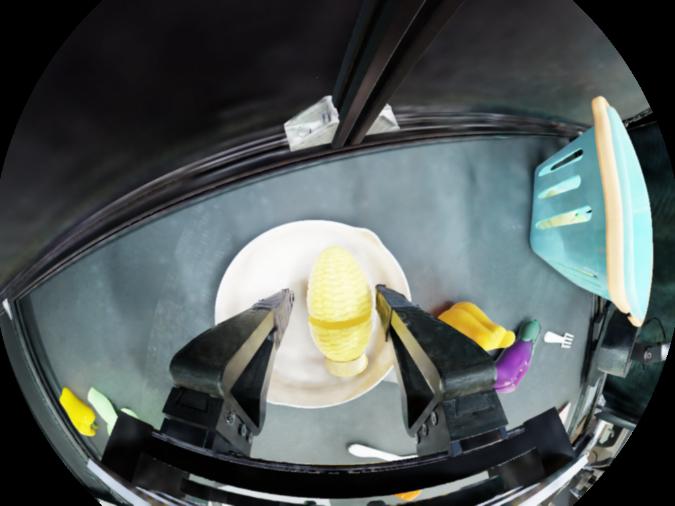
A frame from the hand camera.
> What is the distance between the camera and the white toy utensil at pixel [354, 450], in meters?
The white toy utensil at pixel [354, 450] sits about 0.160 meters away.
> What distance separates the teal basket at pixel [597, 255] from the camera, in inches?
Around 4.2 inches.
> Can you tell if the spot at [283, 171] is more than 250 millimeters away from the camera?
nope
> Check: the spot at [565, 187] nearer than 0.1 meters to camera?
nope
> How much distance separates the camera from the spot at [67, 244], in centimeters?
The depth is 10.8 centimeters.
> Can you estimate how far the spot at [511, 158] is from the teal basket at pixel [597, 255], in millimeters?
Around 141 millimeters, point to point.
